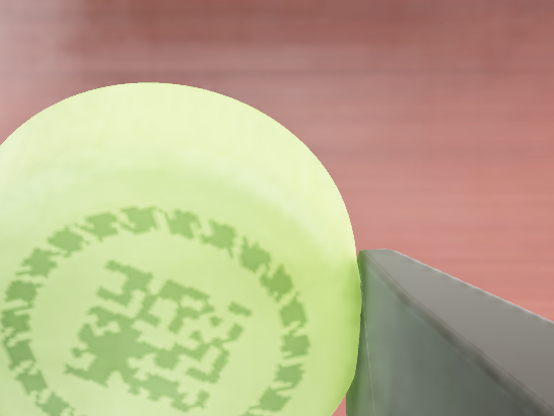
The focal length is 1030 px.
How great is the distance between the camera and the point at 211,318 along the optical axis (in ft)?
0.236

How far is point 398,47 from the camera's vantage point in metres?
0.145

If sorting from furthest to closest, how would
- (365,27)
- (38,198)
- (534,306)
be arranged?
(534,306) > (365,27) > (38,198)

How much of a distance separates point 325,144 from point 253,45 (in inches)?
0.73

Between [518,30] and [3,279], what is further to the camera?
[518,30]

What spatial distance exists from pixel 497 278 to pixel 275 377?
95mm

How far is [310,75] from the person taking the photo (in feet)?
0.479

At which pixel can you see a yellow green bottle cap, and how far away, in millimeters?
(117, 238), 68 millimeters

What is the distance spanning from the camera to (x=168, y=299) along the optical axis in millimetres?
71

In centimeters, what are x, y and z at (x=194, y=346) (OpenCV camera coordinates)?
(-0.6, 1.0, 7.3)

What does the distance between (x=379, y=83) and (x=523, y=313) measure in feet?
0.318

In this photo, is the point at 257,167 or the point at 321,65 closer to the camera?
the point at 257,167

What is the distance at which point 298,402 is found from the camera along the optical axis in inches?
2.99

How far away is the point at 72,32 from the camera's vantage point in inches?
5.56

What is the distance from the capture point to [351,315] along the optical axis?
7.2 cm

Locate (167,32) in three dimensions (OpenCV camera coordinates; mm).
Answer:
(-15, -24, 142)

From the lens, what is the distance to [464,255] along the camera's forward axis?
0.160m

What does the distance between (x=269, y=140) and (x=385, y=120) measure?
0.079 m
